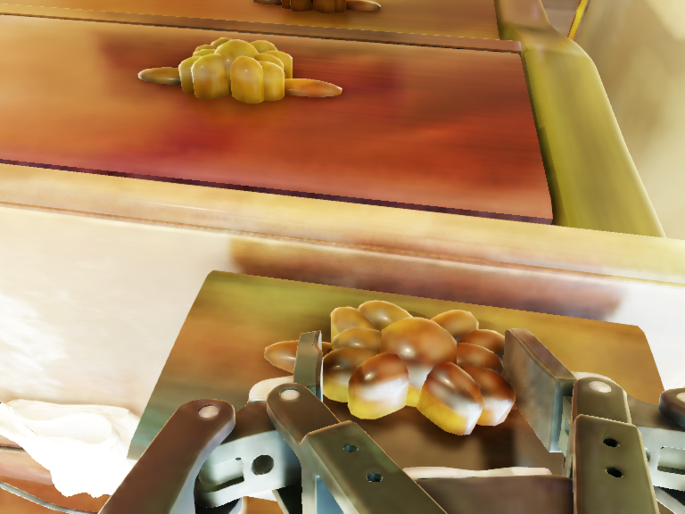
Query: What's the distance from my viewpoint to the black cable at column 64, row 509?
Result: 0.491 meters
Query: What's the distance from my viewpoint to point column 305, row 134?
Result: 0.270 meters
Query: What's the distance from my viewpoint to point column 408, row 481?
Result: 0.083 meters
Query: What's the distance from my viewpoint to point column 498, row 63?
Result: 0.333 meters
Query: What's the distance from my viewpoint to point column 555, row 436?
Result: 0.132 meters
